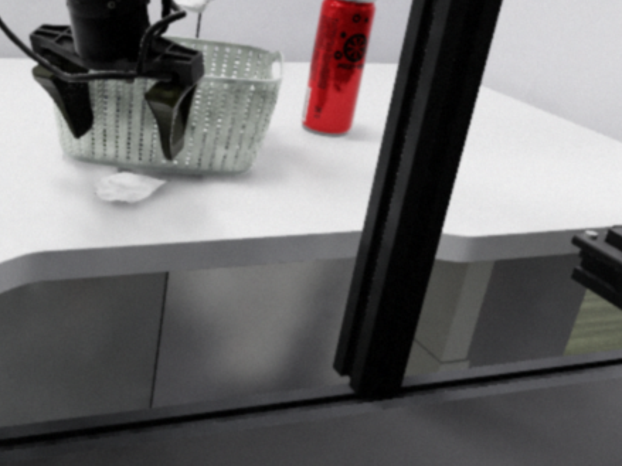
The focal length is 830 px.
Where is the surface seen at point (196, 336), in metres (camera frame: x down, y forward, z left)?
(0.176, 1.393, 0.196)

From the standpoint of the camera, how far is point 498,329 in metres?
1.29

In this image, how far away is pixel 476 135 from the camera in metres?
1.02

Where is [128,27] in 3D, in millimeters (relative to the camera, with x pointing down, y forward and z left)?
(-147, 586, 131)

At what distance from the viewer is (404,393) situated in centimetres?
51.9

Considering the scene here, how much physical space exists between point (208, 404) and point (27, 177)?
323mm

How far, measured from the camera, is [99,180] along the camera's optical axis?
0.70 metres

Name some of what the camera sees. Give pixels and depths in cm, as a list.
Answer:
- red drink can (330, 55): 89.1 cm

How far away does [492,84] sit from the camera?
1.27 metres

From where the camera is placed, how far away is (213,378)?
57.09 inches

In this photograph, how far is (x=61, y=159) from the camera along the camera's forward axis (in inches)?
29.00

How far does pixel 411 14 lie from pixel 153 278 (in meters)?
0.94

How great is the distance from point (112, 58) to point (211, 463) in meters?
0.32

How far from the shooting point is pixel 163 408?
0.45 m
